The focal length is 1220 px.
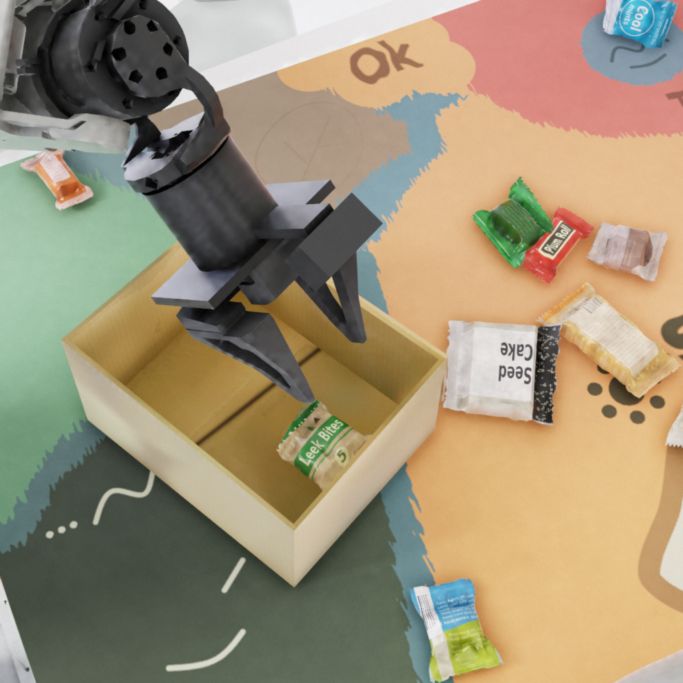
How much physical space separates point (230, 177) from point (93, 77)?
0.293 feet

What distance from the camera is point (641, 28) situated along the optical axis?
3.319 feet

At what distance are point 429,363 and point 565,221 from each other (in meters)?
0.214

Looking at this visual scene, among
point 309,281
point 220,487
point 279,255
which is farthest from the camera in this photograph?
point 220,487

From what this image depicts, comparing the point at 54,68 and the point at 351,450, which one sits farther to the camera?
the point at 351,450

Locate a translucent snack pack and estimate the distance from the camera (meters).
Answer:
(630, 255), 0.890 meters

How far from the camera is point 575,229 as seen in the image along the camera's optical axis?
36.05 inches

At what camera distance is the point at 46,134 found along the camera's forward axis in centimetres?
62.7

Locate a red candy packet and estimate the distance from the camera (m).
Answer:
(563, 236), 0.903 m

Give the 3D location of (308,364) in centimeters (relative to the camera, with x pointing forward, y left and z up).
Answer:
(86.1, 2.3, -1.6)

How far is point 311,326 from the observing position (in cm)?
84.9

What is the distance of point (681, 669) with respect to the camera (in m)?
0.441

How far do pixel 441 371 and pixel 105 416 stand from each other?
224mm

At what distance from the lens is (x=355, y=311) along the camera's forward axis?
2.354 ft

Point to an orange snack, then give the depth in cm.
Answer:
(62, 184), 93.1 cm

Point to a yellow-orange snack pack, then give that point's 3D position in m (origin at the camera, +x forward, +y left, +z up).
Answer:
(579,309), at (0.871, -0.170, 0.023)

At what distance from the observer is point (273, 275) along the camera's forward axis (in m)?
0.663

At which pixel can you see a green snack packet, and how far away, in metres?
(514, 237), 0.905 metres

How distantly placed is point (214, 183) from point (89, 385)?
20.3cm

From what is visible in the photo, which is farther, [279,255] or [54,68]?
[279,255]

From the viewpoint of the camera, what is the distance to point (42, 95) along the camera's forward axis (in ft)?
2.089

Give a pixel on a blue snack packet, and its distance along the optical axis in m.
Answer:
(628, 17), 1.013 m

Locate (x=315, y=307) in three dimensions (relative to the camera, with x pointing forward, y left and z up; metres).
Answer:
(0.821, 0.017, 0.023)
